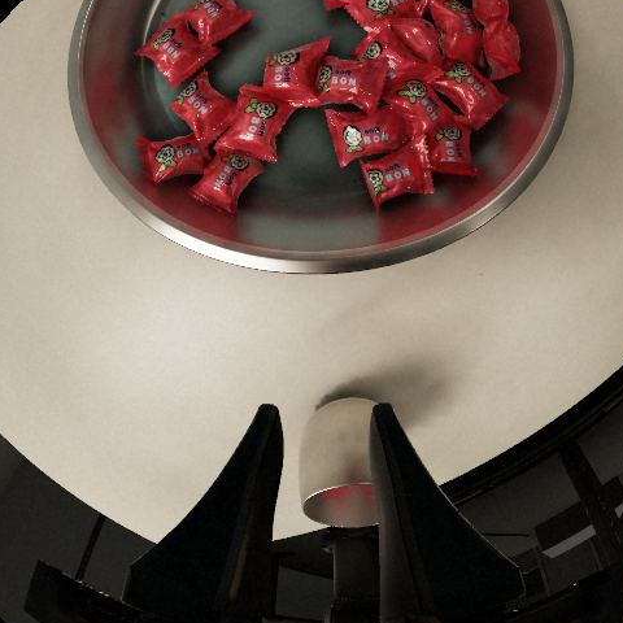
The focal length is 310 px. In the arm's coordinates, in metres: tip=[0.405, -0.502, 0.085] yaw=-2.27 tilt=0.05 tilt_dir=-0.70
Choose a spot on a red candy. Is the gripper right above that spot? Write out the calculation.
Red candy: pixel (261, 123)
Going straight down, the gripper lands at: (327, 311)
Error right in the picture ~ -0.028 m
Error up in the picture ~ 0.100 m
Picture right, in the arm's axes = (cos(yaw), sin(yaw)) = (cos(-2.27), sin(-2.27)) = (-0.644, -0.765)
Picture up, in the arm's axes = (-sin(yaw), cos(yaw)) = (0.765, -0.644)
Move = error right * picture right + error up * picture up = -0.028 * (-0.644, -0.765) + 0.100 * (0.765, -0.644) = (0.095, -0.043) m
New position = tip + move = (0.405, -0.502) + (0.095, -0.043) = (0.500, -0.545) m
Distance to move = sqrt(0.095**2 + (-0.043)**2) = 0.104 m
Lined up (within 0.02 m)? 0.104 >= 0.02, so no
